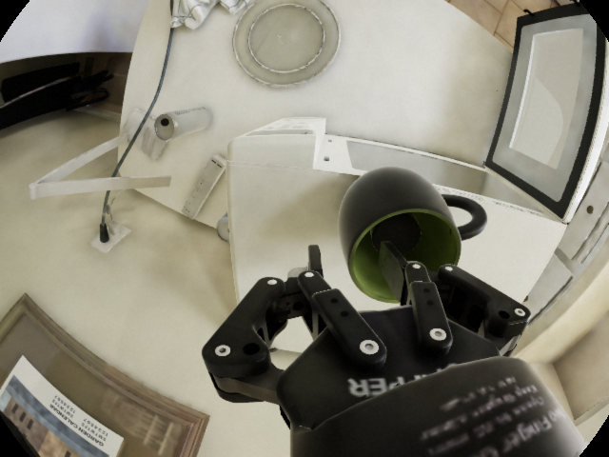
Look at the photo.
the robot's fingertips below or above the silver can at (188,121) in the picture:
below
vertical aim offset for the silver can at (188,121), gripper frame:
147 millimeters up
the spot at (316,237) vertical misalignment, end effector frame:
31 millimeters down
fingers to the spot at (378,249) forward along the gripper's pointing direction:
31 millimeters
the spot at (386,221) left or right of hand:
right
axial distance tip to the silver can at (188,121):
329 millimeters
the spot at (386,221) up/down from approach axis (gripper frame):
20 millimeters up
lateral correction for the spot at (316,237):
15 millimeters to the left
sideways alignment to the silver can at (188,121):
263 millimeters to the left
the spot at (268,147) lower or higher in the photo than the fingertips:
higher
